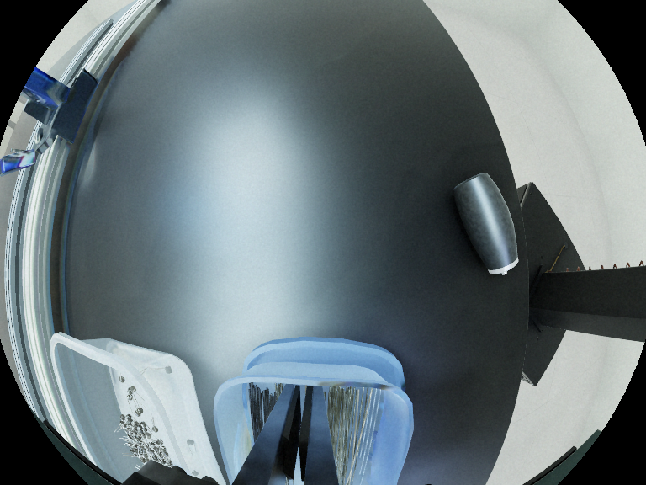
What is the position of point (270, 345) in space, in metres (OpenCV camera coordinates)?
(-0.024, 0.047, 0.097)

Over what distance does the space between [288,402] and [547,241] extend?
0.95 m

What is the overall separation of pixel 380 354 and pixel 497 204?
0.294 feet

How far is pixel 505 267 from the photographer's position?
89mm

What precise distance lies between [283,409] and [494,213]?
12.1 centimetres

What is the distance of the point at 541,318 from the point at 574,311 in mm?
180

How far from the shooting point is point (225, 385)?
7.1 centimetres

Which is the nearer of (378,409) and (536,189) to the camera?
(378,409)

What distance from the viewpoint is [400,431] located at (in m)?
0.07

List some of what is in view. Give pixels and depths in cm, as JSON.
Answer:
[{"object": "black barrel-shaped cylinder", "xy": [488, 221], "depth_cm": 8.9}]

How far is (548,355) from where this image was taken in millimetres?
503

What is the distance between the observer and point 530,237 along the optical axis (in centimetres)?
55.9

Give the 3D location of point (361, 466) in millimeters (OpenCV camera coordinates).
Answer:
(22, 128, 88)

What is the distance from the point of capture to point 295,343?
9.7 cm

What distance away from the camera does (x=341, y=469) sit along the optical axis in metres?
0.09

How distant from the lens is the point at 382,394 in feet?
0.31
